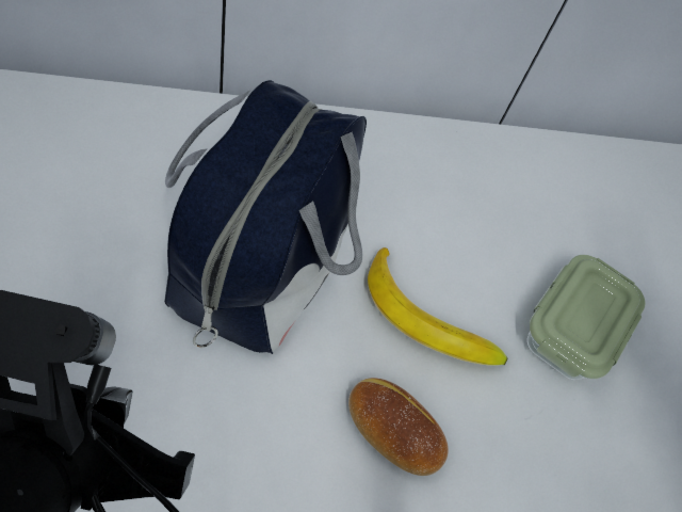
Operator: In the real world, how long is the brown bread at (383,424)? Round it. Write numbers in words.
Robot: Twelve centimetres
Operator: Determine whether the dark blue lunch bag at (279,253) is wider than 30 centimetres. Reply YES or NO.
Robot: NO
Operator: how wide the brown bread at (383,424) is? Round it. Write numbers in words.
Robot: Six centimetres
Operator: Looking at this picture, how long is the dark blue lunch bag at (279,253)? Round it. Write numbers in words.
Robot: Twenty-eight centimetres
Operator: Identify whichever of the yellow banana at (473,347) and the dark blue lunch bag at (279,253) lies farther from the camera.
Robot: The yellow banana
